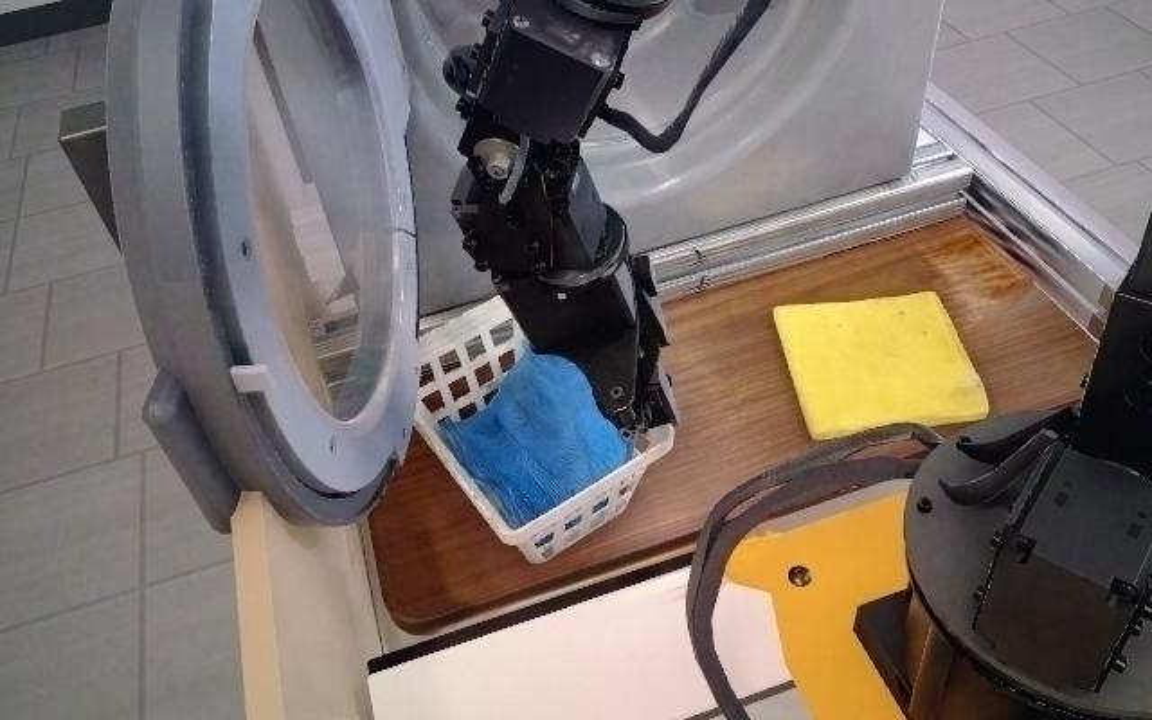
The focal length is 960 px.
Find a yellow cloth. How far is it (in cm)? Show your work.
Pixel: (900, 366)
Edge pixels: (792, 374), (964, 352)
Apparent size = sqrt((964 - 792)**2 + (374 - 352)**2) = 173 px
Physical size ~ 10.2 cm
Depth = focal length * physical size / apparent size = 960 * 10.2 / 173 = 56.6 cm
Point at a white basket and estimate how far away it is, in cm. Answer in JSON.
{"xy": [558, 515], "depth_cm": 44.4}
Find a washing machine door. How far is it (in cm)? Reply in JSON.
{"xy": [220, 267], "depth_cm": 26.3}
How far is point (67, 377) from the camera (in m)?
1.923
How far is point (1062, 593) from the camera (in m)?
0.214
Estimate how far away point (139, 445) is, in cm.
177.3
